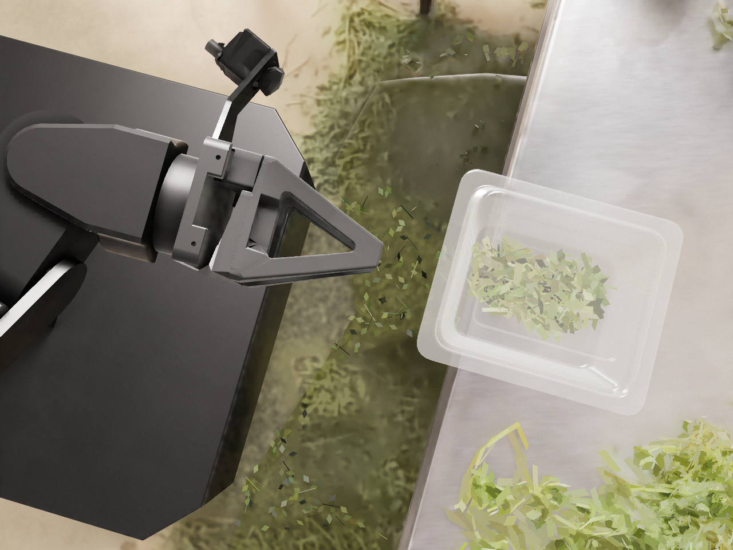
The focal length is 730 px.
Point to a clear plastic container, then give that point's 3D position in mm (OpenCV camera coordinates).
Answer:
[566, 332], at (108, 31, 395)

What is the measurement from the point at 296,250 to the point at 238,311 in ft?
0.633

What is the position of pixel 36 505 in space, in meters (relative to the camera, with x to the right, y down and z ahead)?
(-0.432, 0.302, 0.960)

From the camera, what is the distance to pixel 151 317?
3.241ft

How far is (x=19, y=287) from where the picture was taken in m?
0.378

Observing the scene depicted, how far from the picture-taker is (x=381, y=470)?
1170 millimetres

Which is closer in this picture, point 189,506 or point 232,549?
point 189,506

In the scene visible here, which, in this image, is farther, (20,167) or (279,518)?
(279,518)

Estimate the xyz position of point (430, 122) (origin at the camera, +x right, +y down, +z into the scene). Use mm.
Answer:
(105, -250, 1198)

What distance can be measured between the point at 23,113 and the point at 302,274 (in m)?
0.811

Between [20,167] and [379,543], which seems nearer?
[20,167]

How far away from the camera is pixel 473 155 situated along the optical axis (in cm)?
115.8

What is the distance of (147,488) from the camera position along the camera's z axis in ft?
3.149

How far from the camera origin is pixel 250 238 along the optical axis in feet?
1.256

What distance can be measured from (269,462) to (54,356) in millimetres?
393

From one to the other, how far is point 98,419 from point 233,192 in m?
0.635

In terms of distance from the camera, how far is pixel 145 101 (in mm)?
1026

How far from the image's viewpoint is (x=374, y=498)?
115.9 cm
